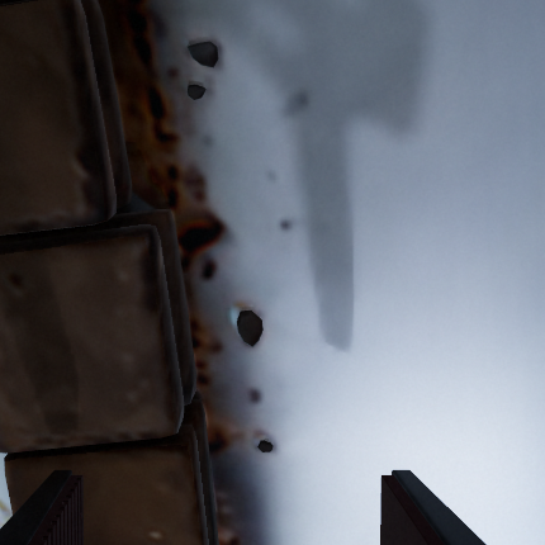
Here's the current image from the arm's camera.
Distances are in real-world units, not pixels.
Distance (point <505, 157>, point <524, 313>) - 4.7cm
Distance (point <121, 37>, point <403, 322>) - 11.6cm
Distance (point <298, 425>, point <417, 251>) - 6.6cm
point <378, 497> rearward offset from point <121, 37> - 3.8cm
